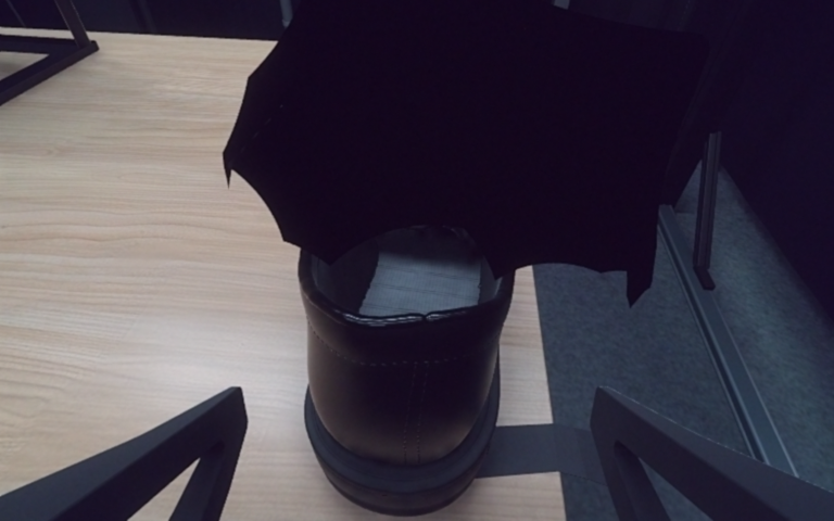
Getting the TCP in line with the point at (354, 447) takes 2 centimeters left and 3 centimeters down.
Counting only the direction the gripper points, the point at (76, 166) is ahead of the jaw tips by 25 centimeters.
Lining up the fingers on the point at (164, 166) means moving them 20 centimeters left and 2 centimeters up.
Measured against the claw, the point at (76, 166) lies left.
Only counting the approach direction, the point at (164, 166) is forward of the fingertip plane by 25 centimeters.
